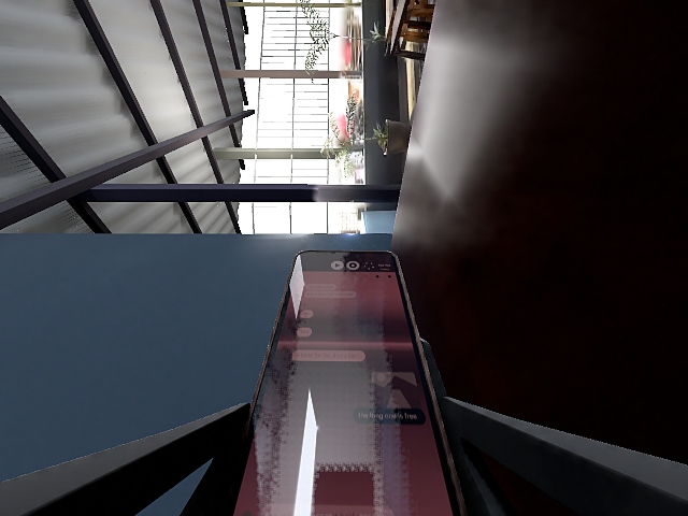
**Question:** So how far away from us is the point at <325, 456> in this picture in mm? Tell me briefly.
**Answer:** Roughly 77 mm.

**Question:** So how far away from us is the point at <350, 342> in this picture in mm? Tell me briefly.
**Answer:** Roughly 109 mm.

**Question:** So how far away from us is the point at <318, 348> in this picture in mm? Tell me briefly.
**Answer:** Roughly 107 mm.

